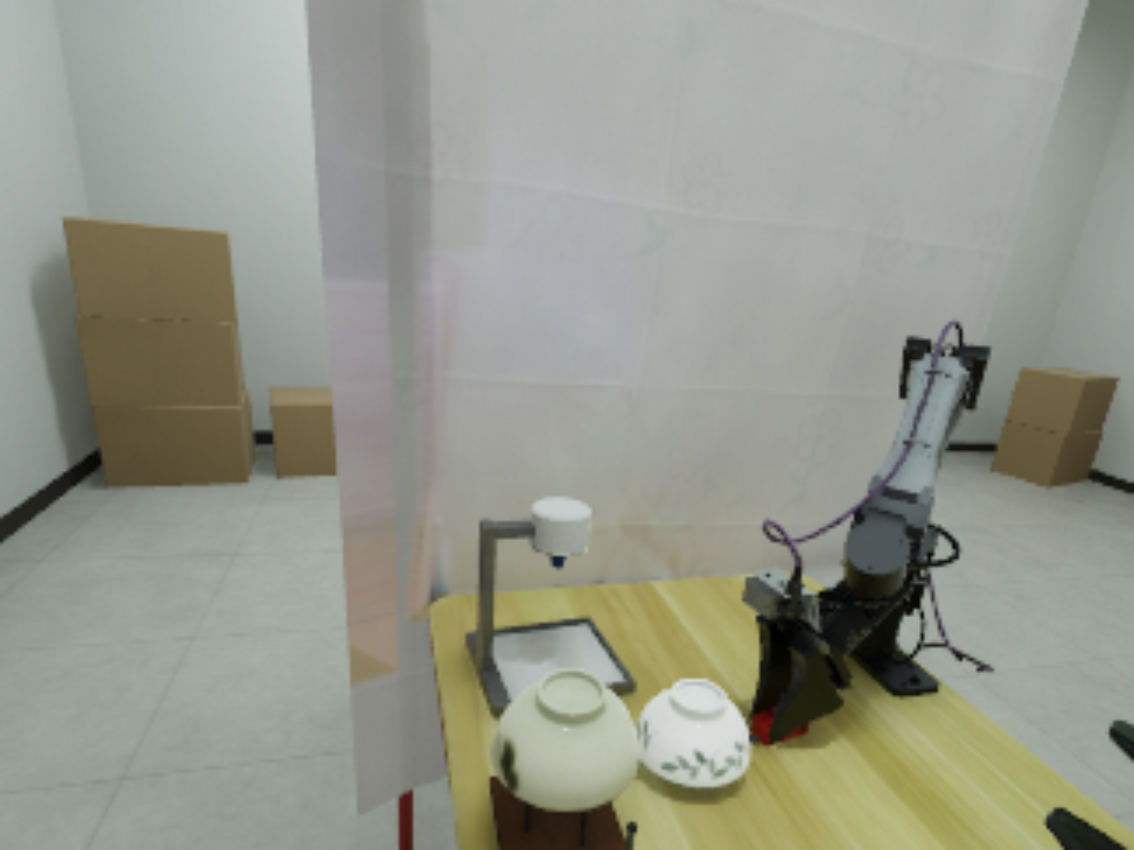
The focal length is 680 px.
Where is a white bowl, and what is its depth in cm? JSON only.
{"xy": [593, 753], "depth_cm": 48.2}
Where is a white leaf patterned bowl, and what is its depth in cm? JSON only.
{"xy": [698, 718], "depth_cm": 61.4}
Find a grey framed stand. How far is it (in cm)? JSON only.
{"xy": [512, 669], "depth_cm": 76.3}
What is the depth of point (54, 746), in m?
1.579
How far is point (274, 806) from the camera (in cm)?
148.0
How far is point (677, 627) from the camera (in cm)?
90.3
